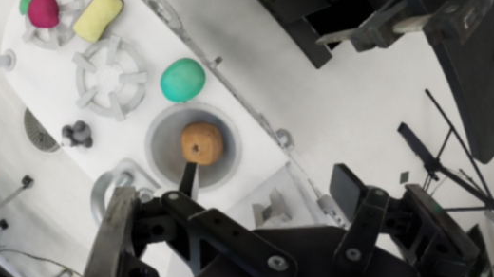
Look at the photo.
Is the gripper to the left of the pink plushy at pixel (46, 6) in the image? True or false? False
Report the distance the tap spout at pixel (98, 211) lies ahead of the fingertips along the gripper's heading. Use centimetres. 9.1 centimetres
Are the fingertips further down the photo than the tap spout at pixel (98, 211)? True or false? False
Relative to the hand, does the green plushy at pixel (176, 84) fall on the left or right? Left
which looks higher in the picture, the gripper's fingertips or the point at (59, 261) The gripper's fingertips
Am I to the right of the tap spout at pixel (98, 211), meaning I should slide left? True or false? True
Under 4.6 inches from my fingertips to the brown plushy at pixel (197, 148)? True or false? False
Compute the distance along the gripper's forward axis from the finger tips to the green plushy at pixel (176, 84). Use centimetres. 19.0 centimetres
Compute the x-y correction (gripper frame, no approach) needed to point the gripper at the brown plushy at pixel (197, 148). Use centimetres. Left by 7.0 centimetres, then down by 8.7 centimetres
